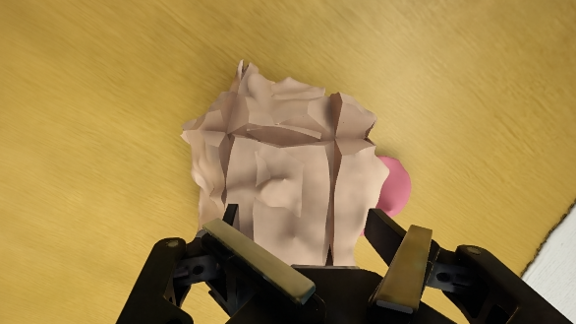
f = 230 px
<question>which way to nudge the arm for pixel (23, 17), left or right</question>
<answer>left</answer>
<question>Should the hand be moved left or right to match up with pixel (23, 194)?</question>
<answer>left</answer>
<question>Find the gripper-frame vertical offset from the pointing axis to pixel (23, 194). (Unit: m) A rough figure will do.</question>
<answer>0.04 meters down</answer>
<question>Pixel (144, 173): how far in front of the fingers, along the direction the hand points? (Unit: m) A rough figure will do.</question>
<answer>0.11 meters</answer>
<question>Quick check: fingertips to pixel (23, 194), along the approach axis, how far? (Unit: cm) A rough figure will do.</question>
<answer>11 centimeters</answer>
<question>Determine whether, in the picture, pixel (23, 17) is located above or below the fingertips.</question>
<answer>above</answer>
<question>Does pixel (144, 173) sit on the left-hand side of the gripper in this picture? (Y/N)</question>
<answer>Y</answer>
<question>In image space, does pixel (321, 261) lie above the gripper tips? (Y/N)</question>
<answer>N</answer>
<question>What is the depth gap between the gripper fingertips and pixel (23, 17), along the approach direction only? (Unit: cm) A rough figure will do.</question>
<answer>11 centimeters</answer>
